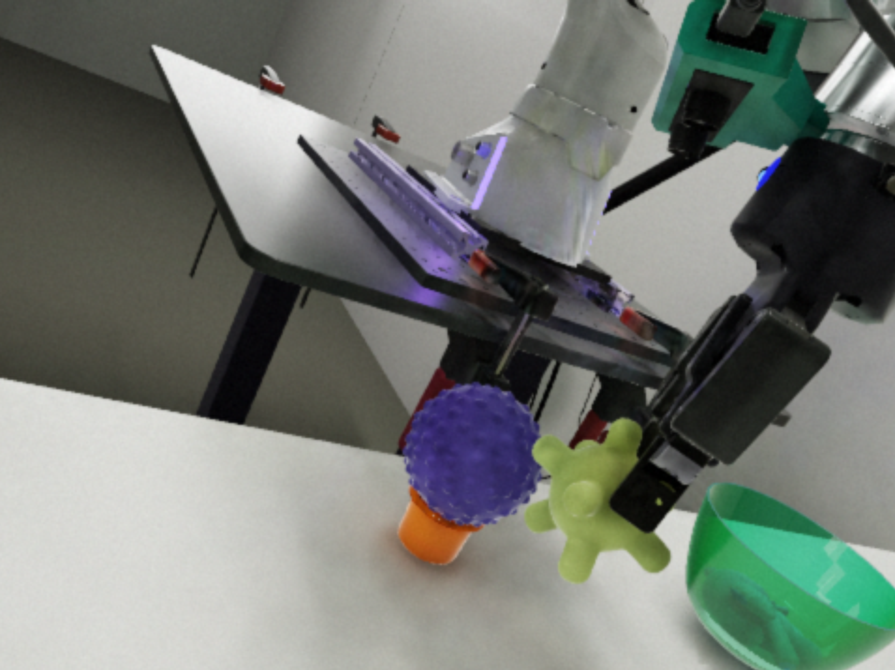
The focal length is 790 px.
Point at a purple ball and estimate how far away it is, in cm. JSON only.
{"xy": [465, 476], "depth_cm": 43.8}
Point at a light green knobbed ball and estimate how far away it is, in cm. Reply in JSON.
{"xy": [579, 493], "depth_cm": 32.8}
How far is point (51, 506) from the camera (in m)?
0.38
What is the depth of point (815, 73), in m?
0.42
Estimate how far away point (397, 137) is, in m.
1.39
